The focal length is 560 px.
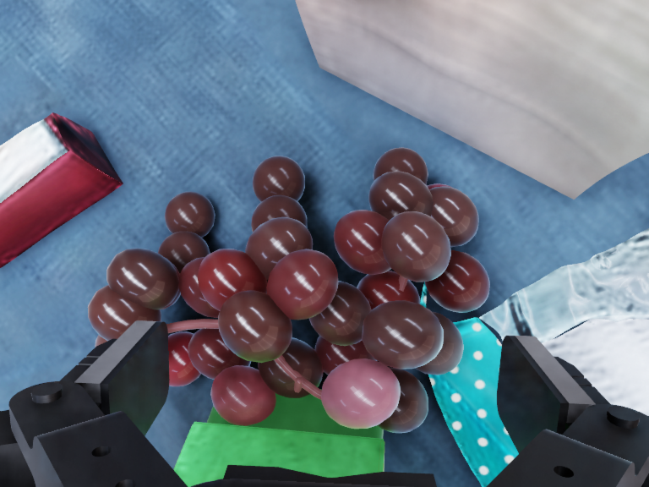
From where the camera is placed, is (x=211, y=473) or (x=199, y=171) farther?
(x=199, y=171)

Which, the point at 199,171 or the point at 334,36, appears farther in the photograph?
the point at 199,171

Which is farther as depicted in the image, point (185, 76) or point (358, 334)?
point (185, 76)

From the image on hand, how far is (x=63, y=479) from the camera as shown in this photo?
0.228 ft

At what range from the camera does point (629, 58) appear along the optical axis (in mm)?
118

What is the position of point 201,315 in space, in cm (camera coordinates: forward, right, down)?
(22.2, -4.9, 2.9)

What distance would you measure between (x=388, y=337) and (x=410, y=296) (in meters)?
0.039

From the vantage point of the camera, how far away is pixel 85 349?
0.227 meters

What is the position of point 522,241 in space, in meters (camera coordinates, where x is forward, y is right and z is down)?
(0.210, 0.074, -0.001)

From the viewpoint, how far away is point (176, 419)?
0.218m

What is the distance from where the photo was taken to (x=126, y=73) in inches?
9.49

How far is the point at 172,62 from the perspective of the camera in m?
0.239

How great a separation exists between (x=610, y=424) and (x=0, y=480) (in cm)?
10.4

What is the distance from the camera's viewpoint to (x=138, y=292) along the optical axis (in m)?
0.172

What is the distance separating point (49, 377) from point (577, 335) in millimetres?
200

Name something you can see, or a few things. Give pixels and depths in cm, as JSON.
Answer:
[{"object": "dark red grapes", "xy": [378, 241], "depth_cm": 16.8}]

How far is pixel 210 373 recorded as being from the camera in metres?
0.194

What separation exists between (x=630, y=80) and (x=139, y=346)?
0.123 meters
